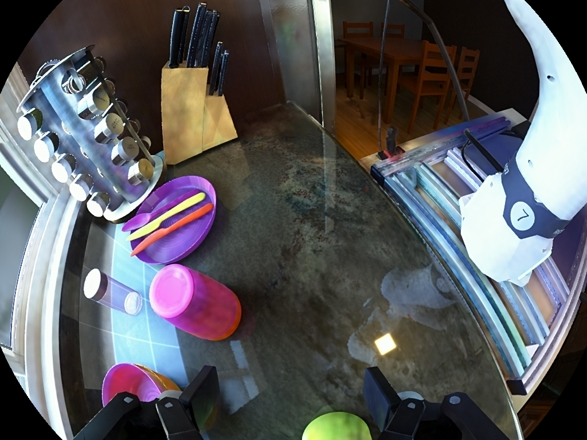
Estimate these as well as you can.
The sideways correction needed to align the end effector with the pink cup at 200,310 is 8.5 centimetres to the left.
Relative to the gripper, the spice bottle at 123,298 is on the left.
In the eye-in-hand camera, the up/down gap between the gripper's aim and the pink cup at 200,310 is 1.8 centimetres up.
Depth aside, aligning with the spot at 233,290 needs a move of 7.8 centimetres to the left and 2.0 centimetres up.
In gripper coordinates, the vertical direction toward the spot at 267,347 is down.
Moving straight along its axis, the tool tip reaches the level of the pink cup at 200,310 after 6.6 centimetres.
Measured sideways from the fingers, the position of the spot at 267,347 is 3.0 centimetres to the left.
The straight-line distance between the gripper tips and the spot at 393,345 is 16.0 centimetres.
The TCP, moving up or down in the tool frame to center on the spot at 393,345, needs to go 4.0 centimetres down.
